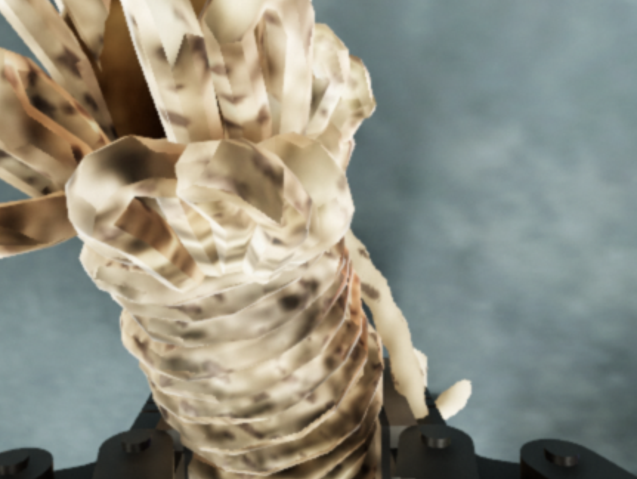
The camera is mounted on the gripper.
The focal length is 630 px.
Pixel column 552, row 96 has a depth from the camera of 12.3 cm.
From the look of it, pixel column 251, row 275 is 7.6 cm from the camera.
The range from the camera to pixel column 274, row 104 is 6.9 cm.
Of pixel column 31, row 453 and pixel column 324, row 231, the lower depth value goes to pixel column 324, row 231.
